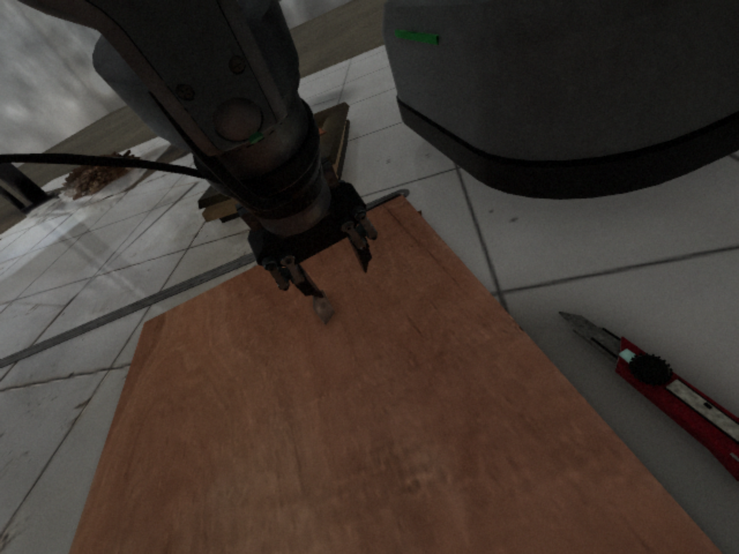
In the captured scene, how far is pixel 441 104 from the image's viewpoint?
45.7cm

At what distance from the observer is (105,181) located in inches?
59.85

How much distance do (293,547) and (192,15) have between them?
341mm

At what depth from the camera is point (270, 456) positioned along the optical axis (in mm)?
325

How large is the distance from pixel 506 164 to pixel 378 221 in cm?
22.4

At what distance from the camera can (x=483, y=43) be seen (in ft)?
1.039

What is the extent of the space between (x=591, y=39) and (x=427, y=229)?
269 millimetres

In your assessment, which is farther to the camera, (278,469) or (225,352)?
(225,352)

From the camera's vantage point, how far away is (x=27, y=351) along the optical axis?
0.661 metres

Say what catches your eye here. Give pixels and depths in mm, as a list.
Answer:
- long metal ruler (61, 338): 648 mm
- red utility knife (641, 368): 252 mm
- pebble (326, 307): 427 mm

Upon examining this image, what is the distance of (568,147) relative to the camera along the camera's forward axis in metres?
0.326

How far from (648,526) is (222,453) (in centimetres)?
36.4

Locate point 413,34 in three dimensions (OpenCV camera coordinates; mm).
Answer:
(60, -329, 440)

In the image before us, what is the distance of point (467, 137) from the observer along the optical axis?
427 millimetres

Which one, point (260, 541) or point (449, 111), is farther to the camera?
point (449, 111)

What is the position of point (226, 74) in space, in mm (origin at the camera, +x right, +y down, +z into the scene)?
(-42, -59, 95)

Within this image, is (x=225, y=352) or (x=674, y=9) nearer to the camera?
(x=674, y=9)

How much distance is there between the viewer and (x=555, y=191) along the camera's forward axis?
360 mm
